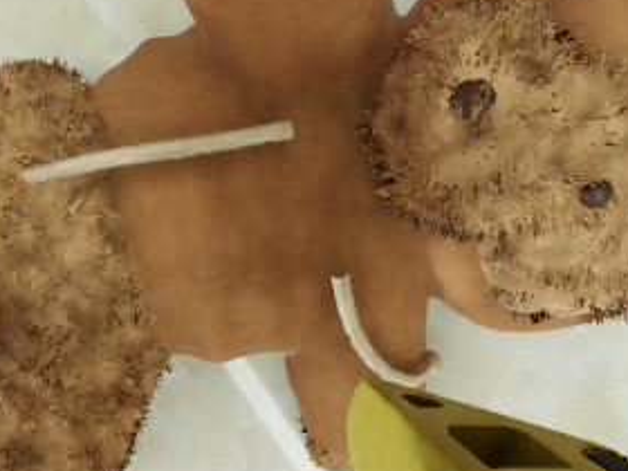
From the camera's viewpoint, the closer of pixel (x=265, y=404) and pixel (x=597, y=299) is pixel (x=597, y=299).
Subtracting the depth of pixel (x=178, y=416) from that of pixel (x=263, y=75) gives -7.6 cm.
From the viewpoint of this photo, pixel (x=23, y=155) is 11.3 cm away.
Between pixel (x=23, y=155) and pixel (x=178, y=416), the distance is 12.5 cm.
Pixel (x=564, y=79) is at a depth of 10.7 cm.
